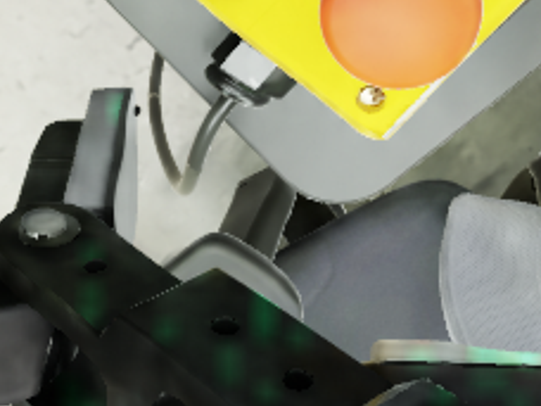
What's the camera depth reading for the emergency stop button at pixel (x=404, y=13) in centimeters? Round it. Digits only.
24
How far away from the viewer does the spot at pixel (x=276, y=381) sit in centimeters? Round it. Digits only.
8
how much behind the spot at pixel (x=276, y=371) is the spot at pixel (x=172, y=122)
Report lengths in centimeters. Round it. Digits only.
113
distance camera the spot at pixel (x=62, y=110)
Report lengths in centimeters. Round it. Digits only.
120
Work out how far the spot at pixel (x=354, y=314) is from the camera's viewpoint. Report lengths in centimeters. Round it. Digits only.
84
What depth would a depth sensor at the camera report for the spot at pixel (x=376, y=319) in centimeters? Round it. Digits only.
84
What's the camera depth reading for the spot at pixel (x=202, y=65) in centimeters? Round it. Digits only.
34
